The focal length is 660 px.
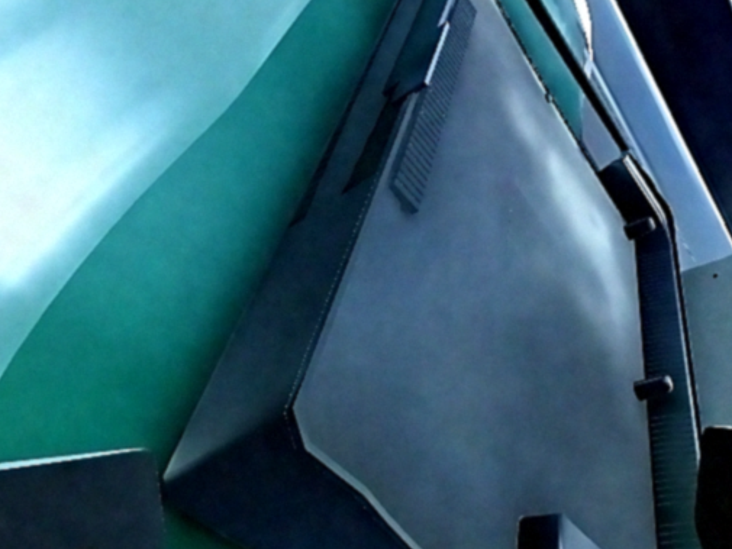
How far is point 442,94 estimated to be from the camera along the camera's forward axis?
31.6 centimetres

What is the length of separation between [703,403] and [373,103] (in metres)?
0.336

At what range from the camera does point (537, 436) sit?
0.285 metres

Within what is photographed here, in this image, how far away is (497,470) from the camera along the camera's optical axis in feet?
0.822

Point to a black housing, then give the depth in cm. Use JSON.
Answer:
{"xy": [463, 442], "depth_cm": 23.9}

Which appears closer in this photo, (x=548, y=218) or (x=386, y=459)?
(x=386, y=459)

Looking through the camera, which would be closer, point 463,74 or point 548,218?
point 463,74

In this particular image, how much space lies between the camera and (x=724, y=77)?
35.80 inches

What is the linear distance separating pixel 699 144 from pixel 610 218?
60.4cm

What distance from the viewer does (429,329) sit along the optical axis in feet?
0.810

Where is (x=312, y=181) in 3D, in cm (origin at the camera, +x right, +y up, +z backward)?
(-1.5, 2.9, -21.4)

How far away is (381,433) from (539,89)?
0.342m

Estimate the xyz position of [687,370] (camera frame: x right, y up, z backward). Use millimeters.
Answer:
(220, -65, -418)

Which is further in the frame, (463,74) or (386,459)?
(463,74)

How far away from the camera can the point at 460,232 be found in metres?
0.293

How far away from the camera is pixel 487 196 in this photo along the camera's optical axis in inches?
13.01

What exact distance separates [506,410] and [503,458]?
0.023 m

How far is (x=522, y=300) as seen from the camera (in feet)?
1.057
